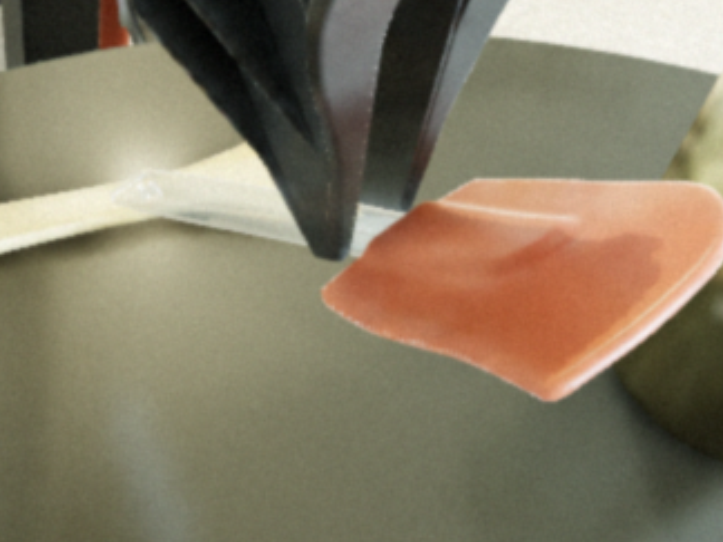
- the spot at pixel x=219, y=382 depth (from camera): 44.4 cm
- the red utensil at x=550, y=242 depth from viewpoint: 21.0 cm
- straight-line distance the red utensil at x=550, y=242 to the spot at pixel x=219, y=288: 27.6 cm
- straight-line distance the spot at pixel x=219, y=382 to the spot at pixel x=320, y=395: 4.0 cm
